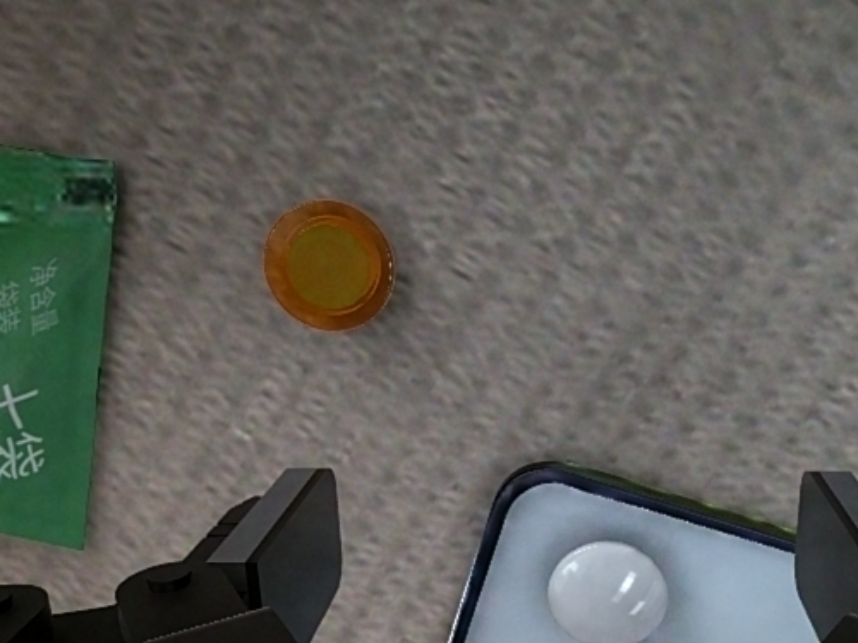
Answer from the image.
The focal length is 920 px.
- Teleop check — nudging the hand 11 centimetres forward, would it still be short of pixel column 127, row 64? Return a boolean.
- False
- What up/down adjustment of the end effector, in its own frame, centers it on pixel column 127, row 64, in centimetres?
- The up/down move of the end effector in its own frame that lines it up with pixel column 127, row 64 is 7.6 centimetres up.
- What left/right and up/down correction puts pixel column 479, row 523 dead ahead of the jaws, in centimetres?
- Move 2.3 centimetres left and 3.4 centimetres down to align with pixel column 479, row 523.
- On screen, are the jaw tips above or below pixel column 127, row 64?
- The jaw tips appear below pixel column 127, row 64 in the photo.
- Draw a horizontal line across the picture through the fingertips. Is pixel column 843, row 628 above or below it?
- Pixel column 843, row 628 appears below the fingertips in the picture.
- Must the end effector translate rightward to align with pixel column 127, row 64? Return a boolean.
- False
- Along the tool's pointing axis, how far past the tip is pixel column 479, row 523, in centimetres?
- Looks like 7.0 centimetres.
